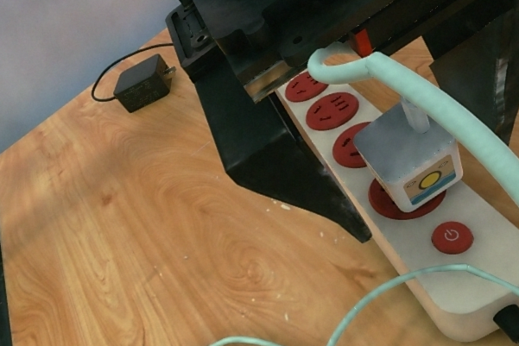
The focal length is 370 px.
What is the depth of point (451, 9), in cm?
9.0
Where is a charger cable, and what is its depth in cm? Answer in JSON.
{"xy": [444, 110], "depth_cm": 4.3}
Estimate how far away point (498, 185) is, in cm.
19.9
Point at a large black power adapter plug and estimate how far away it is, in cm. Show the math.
Location: (133, 93)
Endpoints: (114, 98), (175, 68)
Span in pixels = sqrt((175 - 114)^2 + (98 - 68)^2) = 68 px
Physical span: about 8.2 cm
Distance from the camera = focal length * physical span / span in pixels = 370 * 8.2 / 68 = 44.6 cm
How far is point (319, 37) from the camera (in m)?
0.084
